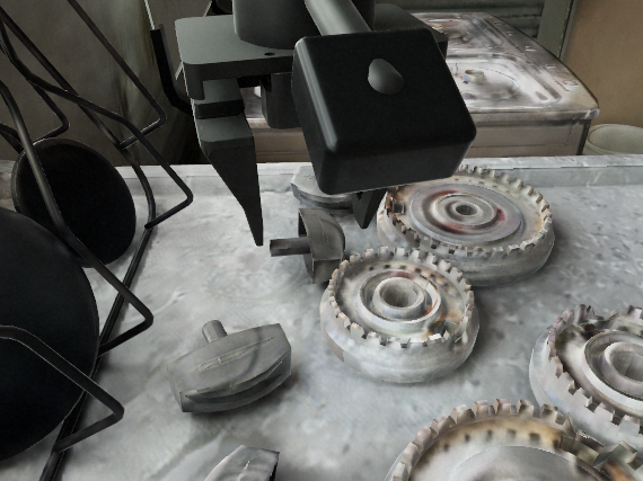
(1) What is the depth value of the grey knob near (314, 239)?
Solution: 270 millimetres.
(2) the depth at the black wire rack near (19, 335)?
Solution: 163 millimetres.
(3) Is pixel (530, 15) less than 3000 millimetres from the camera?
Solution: Yes.
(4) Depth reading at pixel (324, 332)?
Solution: 243 millimetres.
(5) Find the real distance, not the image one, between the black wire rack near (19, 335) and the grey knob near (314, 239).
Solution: 140 millimetres.
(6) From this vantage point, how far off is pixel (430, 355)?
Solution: 223 millimetres.
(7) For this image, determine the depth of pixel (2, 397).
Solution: 195 millimetres.
